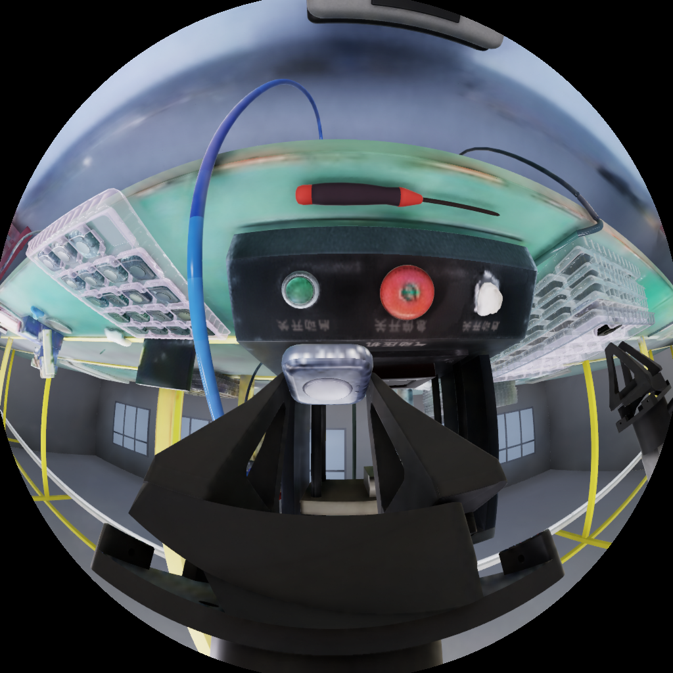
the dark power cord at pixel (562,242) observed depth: 6.0 inches
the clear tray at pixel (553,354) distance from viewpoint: 9.6 inches
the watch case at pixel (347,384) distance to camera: 4.0 inches
